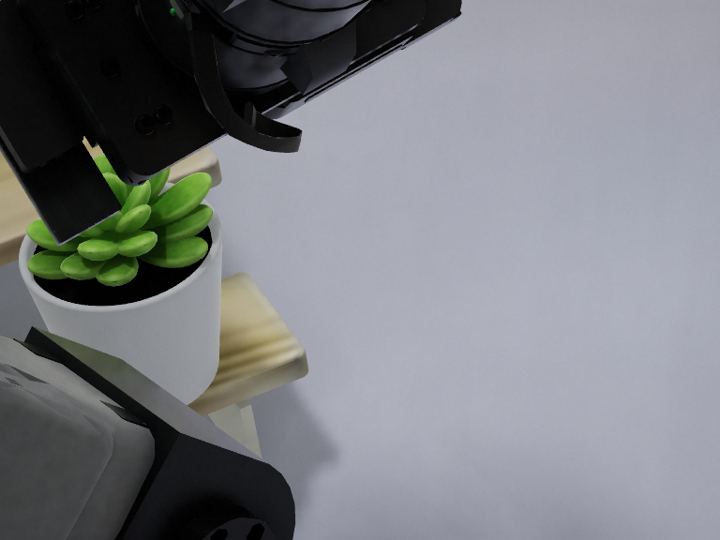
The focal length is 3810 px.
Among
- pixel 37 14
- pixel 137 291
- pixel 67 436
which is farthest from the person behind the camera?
pixel 137 291

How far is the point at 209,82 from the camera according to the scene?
3.284ft

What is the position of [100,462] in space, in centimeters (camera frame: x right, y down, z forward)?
(-6.8, 5.0, 99.6)

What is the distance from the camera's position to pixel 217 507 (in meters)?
1.027

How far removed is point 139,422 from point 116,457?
0.016 metres

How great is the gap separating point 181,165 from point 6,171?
6.0 centimetres

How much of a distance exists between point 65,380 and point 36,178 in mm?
86

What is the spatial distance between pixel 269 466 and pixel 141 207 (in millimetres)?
191

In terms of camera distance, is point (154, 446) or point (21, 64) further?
point (21, 64)

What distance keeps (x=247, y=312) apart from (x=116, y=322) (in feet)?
0.278

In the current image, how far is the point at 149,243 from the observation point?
1.203 meters

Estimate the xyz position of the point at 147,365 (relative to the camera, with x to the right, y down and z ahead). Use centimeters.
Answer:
(-6.8, 3.1, 122.7)

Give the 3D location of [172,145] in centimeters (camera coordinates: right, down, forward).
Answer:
(-5.2, -3.5, 106.4)

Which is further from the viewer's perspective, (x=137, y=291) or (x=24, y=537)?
(x=137, y=291)

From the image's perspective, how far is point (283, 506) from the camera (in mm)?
1047

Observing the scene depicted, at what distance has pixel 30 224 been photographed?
1.225 metres

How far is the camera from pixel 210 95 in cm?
100.2

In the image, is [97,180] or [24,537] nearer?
[24,537]

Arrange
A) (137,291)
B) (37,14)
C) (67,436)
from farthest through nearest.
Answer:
(137,291) → (37,14) → (67,436)

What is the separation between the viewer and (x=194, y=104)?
1.068m

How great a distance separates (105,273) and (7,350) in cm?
19.6

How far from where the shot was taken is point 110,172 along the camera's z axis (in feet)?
4.046

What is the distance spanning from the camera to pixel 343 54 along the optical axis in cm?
103.3
